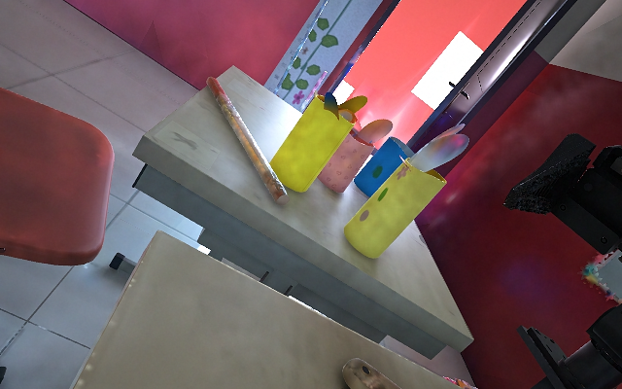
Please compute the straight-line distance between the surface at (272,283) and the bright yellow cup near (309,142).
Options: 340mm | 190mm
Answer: 190mm
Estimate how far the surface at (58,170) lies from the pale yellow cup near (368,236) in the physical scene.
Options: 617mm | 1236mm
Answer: 617mm
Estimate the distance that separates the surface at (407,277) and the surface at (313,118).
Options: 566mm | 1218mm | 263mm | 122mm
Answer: 263mm
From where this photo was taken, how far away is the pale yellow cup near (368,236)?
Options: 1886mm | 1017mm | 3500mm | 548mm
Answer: 548mm
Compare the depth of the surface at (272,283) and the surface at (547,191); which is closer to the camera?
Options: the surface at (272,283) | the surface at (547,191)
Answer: the surface at (547,191)
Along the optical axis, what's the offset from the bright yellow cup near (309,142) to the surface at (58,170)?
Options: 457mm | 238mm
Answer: 238mm
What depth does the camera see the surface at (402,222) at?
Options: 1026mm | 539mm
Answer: 539mm
